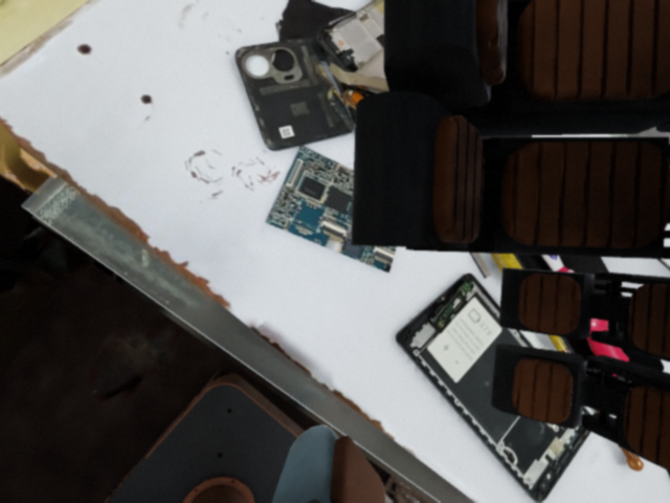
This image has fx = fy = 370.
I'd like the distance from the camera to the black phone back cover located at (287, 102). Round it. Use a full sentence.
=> From where the picture was taken, the black phone back cover located at (287, 102) is about 10 in away.
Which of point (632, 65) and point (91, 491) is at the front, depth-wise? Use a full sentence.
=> Between point (632, 65) and point (91, 491), the one more in the foreground is point (632, 65).
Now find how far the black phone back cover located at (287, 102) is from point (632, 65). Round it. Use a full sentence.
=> The black phone back cover located at (287, 102) lies at a distance from point (632, 65) of about 9 in.
